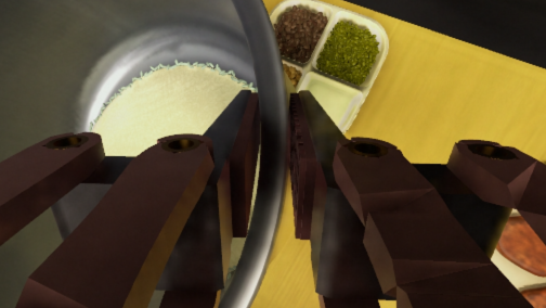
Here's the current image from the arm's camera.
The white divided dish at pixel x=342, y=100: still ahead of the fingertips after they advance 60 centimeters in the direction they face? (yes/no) no
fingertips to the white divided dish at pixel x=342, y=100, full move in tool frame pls right by 8.6 centimeters, down by 6.2 centimeters and forward by 27.8 centimeters
